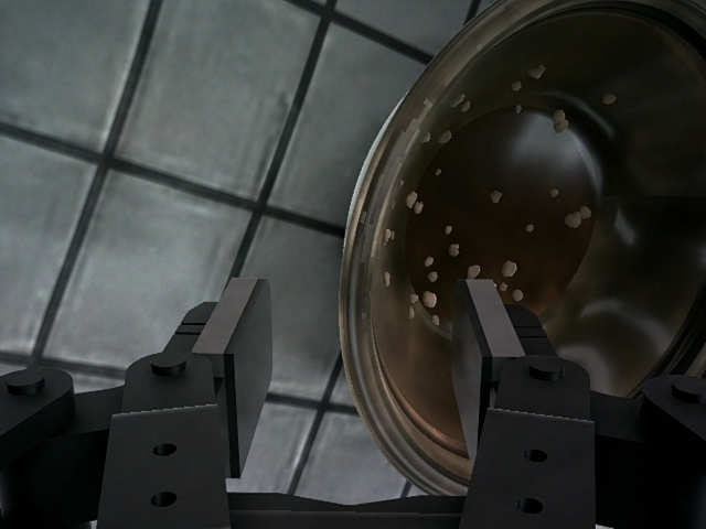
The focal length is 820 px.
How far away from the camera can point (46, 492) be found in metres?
0.110

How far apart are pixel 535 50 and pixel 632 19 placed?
0.023 m

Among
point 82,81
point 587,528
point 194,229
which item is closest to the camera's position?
point 587,528

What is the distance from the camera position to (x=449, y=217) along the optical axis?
0.213 meters

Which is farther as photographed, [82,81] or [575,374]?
[82,81]

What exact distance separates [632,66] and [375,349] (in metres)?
0.098

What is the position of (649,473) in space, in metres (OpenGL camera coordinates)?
(0.039, -0.028, -0.108)

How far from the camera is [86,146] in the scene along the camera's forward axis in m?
0.169

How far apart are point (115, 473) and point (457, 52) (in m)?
0.105

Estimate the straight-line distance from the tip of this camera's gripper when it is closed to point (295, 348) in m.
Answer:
0.057

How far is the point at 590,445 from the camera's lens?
0.286 feet

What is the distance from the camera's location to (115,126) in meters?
0.171

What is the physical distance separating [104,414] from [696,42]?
6.24 inches

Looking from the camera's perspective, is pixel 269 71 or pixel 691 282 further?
pixel 691 282

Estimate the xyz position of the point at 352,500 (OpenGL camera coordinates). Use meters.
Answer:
(0.000, -0.068, -0.233)

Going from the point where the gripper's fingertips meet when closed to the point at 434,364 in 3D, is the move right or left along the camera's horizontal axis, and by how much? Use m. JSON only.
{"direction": "right", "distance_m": 0.019}

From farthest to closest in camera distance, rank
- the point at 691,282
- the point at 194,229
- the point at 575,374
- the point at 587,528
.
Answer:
the point at 691,282 → the point at 194,229 → the point at 575,374 → the point at 587,528

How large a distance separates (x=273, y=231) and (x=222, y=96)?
34mm

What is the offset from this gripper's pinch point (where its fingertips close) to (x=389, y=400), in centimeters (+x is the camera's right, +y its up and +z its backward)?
(0.6, -1.6, -2.0)

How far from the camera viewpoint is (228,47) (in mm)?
177

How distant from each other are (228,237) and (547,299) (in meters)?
0.097

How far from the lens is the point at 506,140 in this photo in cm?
21.3

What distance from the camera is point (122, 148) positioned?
0.173m

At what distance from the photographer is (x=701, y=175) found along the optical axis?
0.220 meters

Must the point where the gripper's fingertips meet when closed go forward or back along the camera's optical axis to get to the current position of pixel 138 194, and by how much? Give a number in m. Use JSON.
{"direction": "forward", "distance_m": 0.022}

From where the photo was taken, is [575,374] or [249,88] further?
[249,88]

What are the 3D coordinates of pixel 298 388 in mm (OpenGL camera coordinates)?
(-14, -33, -214)
